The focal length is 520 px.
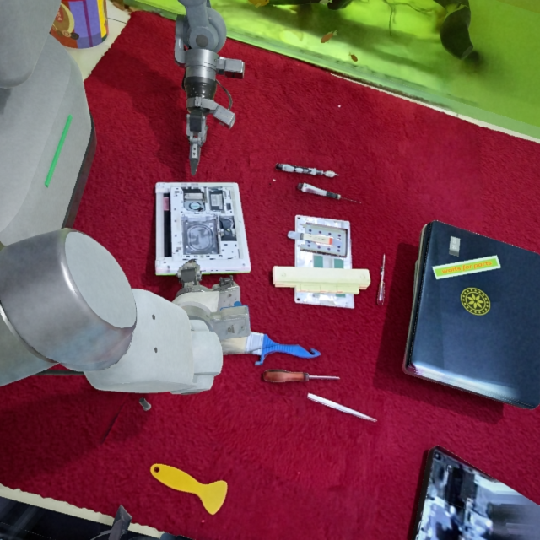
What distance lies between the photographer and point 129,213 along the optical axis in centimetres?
109.6

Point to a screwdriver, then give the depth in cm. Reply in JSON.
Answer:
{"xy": [267, 375], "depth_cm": 94.0}

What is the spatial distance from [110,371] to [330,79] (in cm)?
115.3

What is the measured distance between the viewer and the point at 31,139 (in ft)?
2.704

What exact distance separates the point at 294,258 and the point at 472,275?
0.355 m

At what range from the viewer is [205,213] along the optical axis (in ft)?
3.533

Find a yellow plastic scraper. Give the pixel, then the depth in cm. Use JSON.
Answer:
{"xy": [170, 479], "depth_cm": 84.4}

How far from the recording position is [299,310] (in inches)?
40.90

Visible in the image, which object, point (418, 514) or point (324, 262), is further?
point (324, 262)

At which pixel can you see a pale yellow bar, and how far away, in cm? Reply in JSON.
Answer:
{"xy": [345, 278], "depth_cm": 106.3}

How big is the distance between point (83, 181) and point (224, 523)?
677 mm

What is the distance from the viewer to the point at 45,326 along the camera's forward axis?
0.336 metres

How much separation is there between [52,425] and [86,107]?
59.0 cm

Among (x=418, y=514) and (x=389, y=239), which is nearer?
(x=418, y=514)

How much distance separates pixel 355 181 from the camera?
48.64 inches

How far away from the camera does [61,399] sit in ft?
2.906

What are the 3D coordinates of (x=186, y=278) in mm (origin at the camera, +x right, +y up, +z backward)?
(-139, -13, -862)

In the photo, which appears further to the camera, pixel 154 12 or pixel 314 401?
pixel 154 12

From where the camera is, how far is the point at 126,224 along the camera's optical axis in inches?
42.62

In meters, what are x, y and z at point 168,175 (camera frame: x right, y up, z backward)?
(-0.227, 0.212, -1.164)
